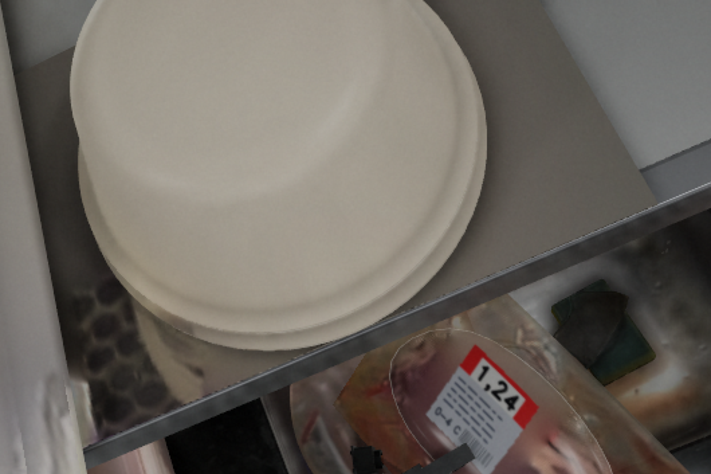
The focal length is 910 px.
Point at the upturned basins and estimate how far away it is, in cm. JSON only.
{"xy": [338, 143], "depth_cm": 31.6}
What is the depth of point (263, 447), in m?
1.03
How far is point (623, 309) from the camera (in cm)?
113.7
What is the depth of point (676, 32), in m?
0.39
